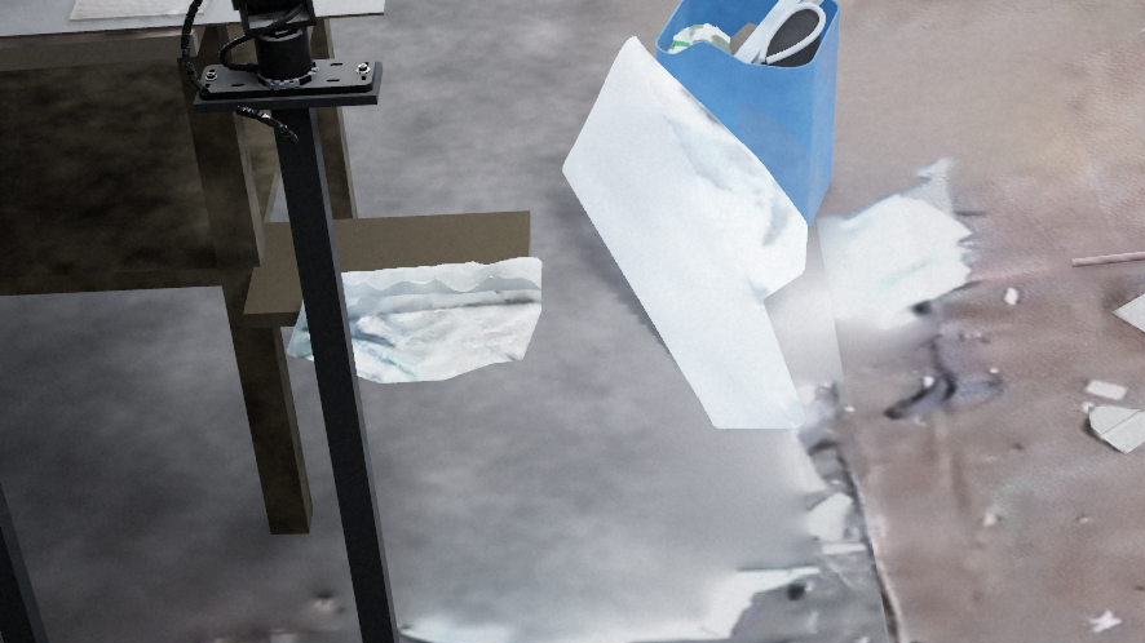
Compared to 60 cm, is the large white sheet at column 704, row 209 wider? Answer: No
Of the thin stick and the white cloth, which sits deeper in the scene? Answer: Depth comparison of the thin stick and the white cloth: the farther is the thin stick.
